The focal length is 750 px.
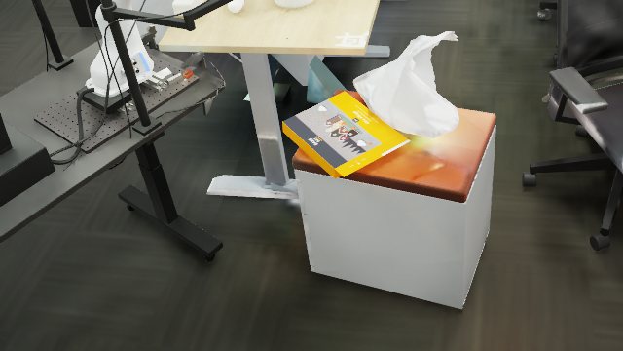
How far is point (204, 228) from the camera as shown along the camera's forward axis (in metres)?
2.987

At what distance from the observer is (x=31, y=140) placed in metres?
2.173

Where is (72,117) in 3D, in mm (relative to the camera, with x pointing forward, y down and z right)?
(2375, -183, -757)

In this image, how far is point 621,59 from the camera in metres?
2.773

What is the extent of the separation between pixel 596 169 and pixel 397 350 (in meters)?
1.064

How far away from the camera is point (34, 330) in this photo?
269.6cm

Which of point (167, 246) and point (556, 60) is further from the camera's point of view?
point (556, 60)

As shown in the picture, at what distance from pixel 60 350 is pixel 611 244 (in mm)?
1988

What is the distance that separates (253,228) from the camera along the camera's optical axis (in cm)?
295.7

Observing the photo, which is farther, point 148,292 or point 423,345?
point 148,292

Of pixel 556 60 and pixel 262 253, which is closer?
pixel 262 253

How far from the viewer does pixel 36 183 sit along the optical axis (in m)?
2.167

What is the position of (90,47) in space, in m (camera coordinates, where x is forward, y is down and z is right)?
(2.718, -0.464, -0.802)

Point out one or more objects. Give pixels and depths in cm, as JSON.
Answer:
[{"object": "thin illustrated box", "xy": [354, 145], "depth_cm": 231.7}, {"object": "crumpled white sheet", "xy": [392, 91], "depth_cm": 232.4}]

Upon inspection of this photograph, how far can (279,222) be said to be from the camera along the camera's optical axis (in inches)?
116.73

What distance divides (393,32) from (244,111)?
0.945 m

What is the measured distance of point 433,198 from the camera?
7.364 ft

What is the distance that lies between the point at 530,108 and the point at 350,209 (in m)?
1.296
